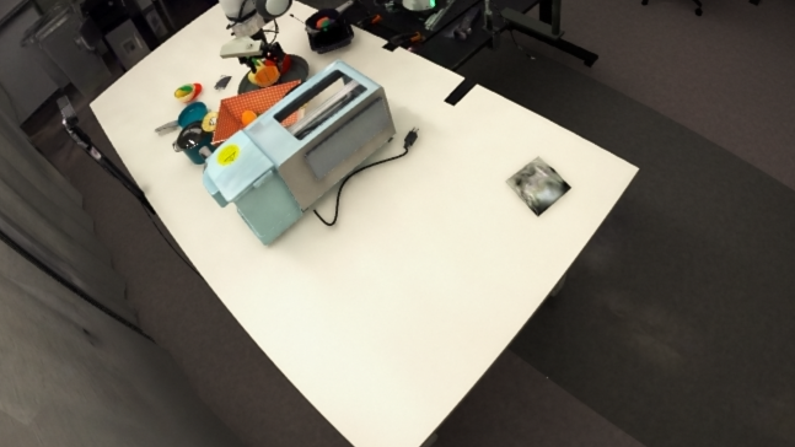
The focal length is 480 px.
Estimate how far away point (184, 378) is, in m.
1.646
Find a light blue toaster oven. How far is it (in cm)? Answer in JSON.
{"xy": [250, 178], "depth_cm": 98.5}
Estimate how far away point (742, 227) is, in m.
1.869
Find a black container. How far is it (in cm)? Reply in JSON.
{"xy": [334, 30], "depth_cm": 154.1}
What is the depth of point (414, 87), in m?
1.407
